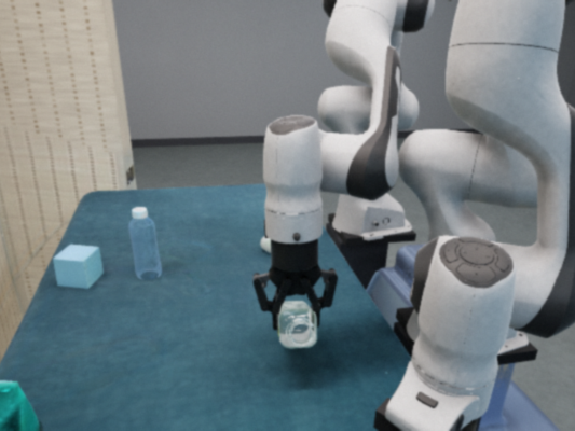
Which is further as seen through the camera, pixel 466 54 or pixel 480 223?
pixel 480 223

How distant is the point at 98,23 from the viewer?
1.49 meters

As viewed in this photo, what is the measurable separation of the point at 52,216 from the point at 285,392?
50.86 inches

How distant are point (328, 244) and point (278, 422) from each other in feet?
2.04

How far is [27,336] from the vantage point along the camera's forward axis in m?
0.90

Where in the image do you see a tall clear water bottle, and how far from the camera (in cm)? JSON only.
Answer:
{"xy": [144, 248], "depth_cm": 105.4}

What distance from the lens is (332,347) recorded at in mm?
890

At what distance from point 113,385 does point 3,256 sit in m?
1.14

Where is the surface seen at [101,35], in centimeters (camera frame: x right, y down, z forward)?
(-57.6, -56.1, 150.4)

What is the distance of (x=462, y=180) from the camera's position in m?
0.74

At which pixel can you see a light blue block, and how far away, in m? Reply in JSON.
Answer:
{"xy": [67, 263], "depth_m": 1.036}

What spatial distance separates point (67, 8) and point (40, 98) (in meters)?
0.30

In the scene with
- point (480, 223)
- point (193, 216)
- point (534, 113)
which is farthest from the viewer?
point (193, 216)

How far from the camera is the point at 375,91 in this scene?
74.8cm

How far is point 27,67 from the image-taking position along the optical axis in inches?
59.85

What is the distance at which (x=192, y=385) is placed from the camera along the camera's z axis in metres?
0.79

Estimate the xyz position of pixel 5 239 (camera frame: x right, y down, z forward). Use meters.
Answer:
(-1.008, 0.087, 1.743)

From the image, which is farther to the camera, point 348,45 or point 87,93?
point 87,93

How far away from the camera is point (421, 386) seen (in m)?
0.49
